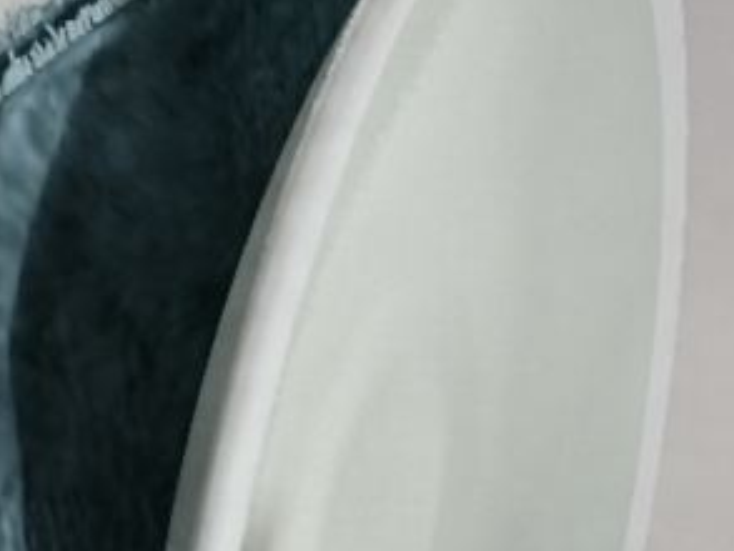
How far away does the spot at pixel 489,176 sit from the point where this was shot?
234 mm
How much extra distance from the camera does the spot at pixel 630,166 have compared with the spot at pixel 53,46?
111 mm
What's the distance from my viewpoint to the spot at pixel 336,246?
179 mm
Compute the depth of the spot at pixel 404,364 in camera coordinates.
218 mm
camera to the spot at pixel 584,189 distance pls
267 mm
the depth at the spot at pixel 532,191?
252 mm
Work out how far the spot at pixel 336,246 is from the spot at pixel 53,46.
41 mm
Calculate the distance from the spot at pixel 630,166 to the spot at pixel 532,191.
30 mm
